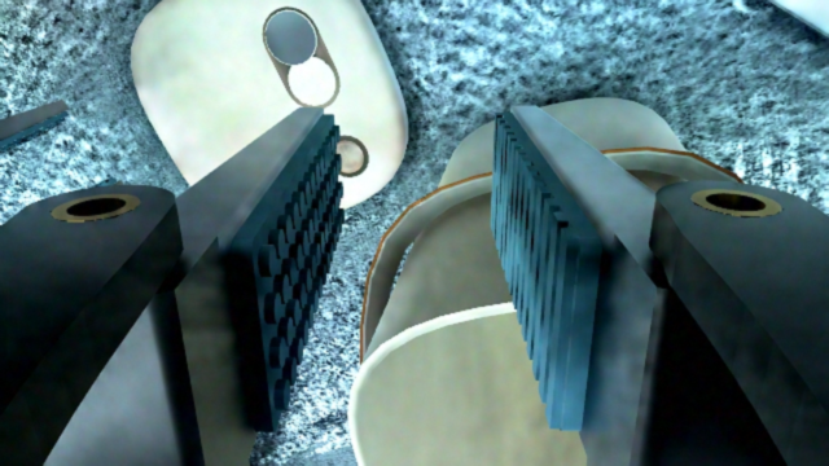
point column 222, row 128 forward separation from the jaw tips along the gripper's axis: 0.166m.
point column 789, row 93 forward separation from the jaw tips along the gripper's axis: 0.141m.
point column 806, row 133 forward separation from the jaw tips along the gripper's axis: 0.141m.
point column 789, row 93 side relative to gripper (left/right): Right.
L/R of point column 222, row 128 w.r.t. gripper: Left.
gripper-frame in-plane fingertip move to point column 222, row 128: Left 0.088m, down 0.029m.
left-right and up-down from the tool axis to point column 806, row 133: Right 0.158m, down 0.025m.
